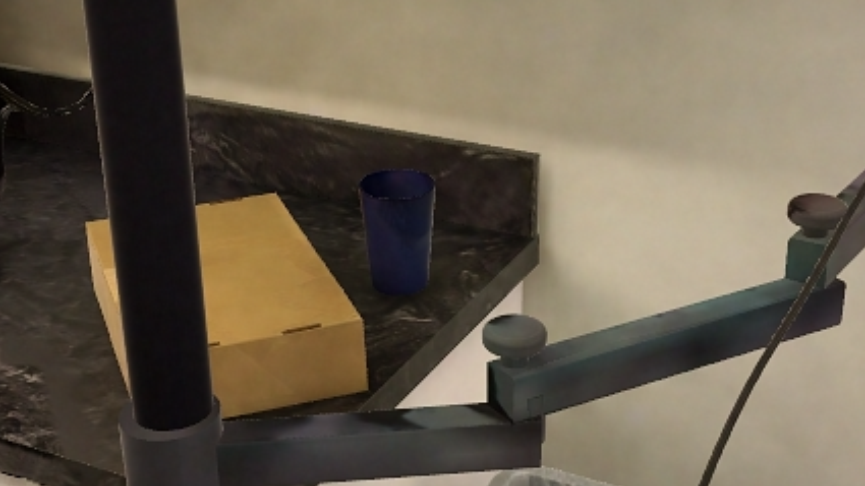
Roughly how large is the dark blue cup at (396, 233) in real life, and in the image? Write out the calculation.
Actual size ~ 13.7 cm
Opposite edges: (396, 169), (396, 294)
Apparent size = 294 - 169 = 125 px
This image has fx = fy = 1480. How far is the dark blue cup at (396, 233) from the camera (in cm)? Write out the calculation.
Distance = focal length * actual size / apparent size = 1480 * 13.7 / 125 = 162.2 cm
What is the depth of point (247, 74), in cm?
182.0
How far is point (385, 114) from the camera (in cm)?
175.0
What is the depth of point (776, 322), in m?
0.69
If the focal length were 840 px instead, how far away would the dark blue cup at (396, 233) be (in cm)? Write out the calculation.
Distance = focal length * actual size / apparent size = 840 * 13.7 / 125 = 92.1 cm
